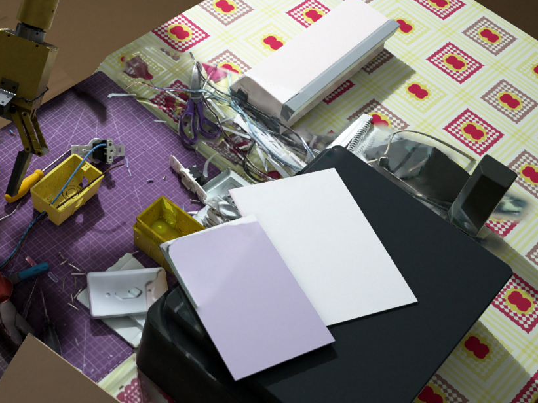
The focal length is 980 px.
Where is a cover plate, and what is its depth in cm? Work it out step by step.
Pixel: (113, 301)
Edges: (88, 296), (167, 288)
Span in the image = √((167 - 88)² + (296 - 288)²) = 79 px
Physical span ≈ 11.7 cm
Depth = focal length × physical span / span in the image = 980 × 11.7 / 79 = 145.1 cm
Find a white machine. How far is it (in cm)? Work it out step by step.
Pixel: (298, 84)
Edges: (296, 36), (338, 86)
Span in the image = √((338 - 296)² + (86 - 36)²) = 65 px
Physical span ≈ 12.1 cm
Depth = focal length × physical span / span in the image = 980 × 12.1 / 65 = 182.4 cm
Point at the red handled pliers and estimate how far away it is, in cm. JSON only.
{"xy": [1, 290], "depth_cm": 138.2}
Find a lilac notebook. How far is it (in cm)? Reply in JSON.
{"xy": [259, 315], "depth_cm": 126.3}
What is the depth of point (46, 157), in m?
1.587
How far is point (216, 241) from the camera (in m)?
1.328
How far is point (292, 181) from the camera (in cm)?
142.6
